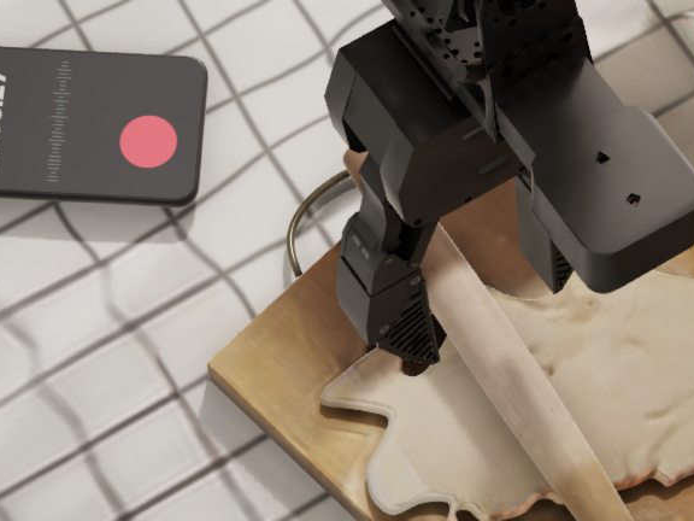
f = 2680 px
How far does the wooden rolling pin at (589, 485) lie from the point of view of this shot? 114.7 cm
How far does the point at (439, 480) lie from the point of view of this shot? 117.4 cm
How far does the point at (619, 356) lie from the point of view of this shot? 119.3 cm
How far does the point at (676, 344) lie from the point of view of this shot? 119.6 cm
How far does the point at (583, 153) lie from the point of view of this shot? 91.8 cm
